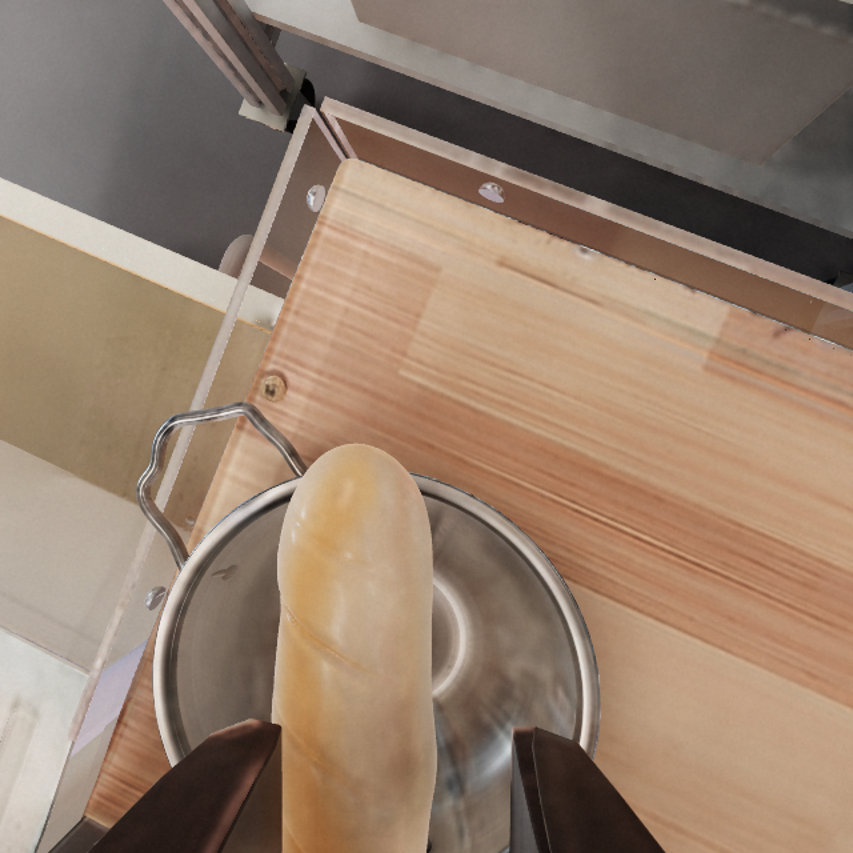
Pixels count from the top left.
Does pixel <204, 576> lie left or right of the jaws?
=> left
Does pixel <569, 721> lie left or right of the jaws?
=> right
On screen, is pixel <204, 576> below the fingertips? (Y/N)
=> N.
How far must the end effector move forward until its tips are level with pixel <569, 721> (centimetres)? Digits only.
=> 3.4
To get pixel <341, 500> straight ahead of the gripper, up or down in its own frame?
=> up
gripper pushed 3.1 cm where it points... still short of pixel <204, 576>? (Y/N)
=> Y.
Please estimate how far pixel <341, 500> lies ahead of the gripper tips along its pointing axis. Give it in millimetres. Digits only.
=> 12
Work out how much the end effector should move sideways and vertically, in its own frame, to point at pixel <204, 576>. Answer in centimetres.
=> 4.4 left, 2.0 up
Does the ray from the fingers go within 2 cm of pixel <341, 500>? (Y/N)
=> N.
